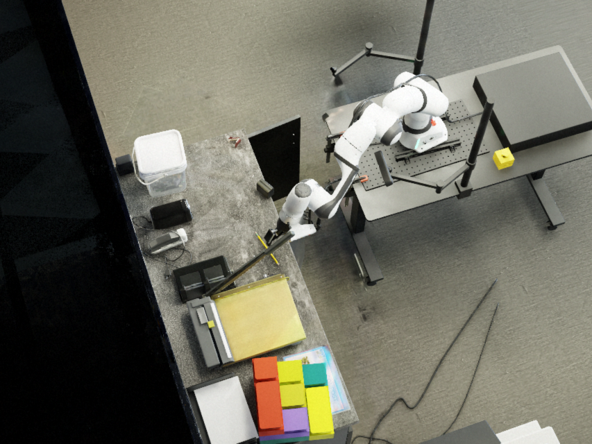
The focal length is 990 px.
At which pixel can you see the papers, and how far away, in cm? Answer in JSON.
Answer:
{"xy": [214, 405], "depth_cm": 384.8}

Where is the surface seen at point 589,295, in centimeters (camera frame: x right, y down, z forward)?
(149.1, 37.6, 508.7)

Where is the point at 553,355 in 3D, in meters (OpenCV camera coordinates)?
(1.271, 0.660, 4.941)

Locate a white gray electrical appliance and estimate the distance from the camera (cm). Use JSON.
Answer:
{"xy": [156, 248], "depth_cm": 420.5}

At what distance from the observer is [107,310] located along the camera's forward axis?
503.5 cm

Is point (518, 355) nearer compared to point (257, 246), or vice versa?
point (257, 246)

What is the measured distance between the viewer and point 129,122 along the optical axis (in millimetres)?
5548

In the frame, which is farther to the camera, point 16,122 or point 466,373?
point 466,373

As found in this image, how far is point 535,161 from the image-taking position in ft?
14.917

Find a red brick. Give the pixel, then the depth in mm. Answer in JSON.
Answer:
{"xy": [266, 399], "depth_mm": 3737}

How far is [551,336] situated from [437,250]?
0.712m

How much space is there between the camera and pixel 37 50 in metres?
3.718

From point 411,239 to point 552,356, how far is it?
916mm

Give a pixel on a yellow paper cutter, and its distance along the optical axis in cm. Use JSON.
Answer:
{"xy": [225, 326], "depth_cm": 404.1}

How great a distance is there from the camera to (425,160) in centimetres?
453.1

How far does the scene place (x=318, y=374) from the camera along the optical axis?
12.853 feet

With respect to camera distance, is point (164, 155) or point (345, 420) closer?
point (345, 420)

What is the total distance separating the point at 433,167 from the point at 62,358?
2049mm

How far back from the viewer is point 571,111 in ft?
14.971

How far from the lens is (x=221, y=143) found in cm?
449.5

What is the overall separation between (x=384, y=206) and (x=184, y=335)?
106.6 cm
